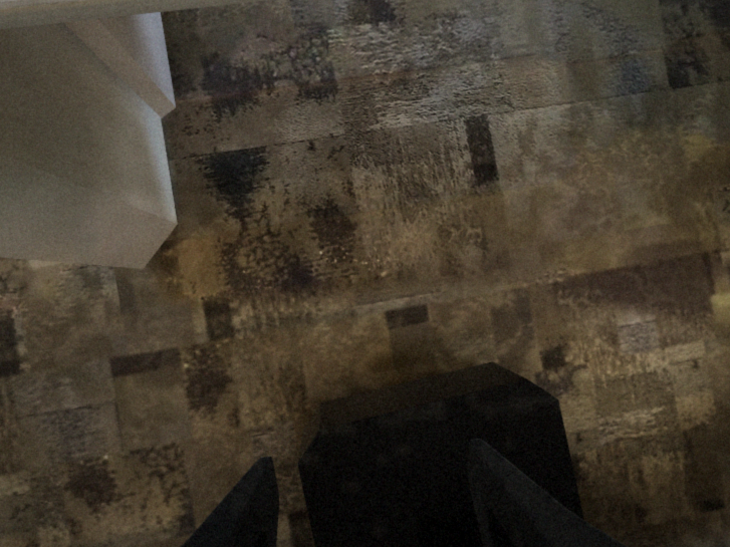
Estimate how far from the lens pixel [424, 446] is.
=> It's roughly 966 mm from the lens.
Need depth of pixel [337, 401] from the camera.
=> Looks like 1126 mm.
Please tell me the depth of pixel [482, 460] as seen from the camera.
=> About 93 mm from the camera.
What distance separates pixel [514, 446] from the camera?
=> That's 984 mm.
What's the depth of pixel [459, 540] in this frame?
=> Pixel [459, 540] sits about 971 mm away.
